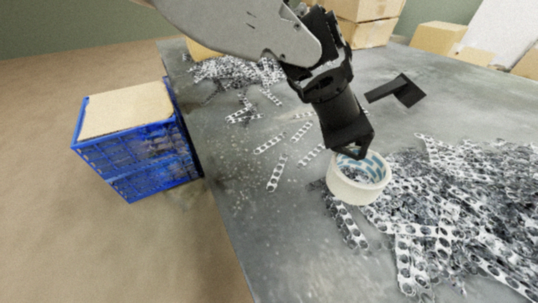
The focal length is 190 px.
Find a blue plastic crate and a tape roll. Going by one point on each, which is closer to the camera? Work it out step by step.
Blue plastic crate: pixel (135, 153), depth ~ 120.4 cm
Tape roll: pixel (358, 194), depth ~ 29.1 cm
Compare the depths: 29.1 < 120.4
Closer to the camera: tape roll
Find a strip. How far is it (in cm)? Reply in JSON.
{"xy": [506, 187], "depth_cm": 31.2}
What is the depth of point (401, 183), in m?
0.355
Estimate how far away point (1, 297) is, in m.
1.014
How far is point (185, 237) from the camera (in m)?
1.223
